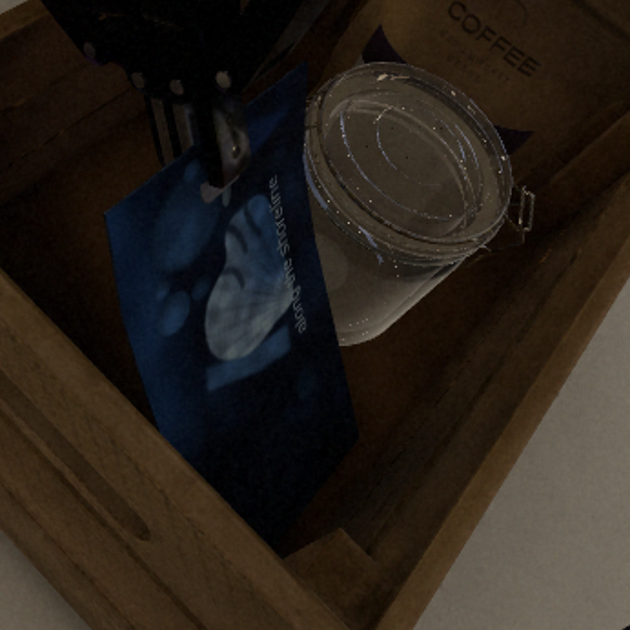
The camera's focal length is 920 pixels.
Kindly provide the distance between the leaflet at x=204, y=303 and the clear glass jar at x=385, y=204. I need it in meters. Straight line: 0.090 m.
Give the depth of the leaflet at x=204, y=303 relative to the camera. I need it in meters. Looks like 0.311 m.
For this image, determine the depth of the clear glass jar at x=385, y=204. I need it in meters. Close to 0.359 m.
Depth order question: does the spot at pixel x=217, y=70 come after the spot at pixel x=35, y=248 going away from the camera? No
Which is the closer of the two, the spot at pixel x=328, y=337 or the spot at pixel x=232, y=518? The nearer one is the spot at pixel x=232, y=518.
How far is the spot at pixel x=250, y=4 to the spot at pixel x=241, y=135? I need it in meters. Just about 0.060 m.
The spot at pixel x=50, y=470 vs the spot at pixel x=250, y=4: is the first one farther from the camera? Yes
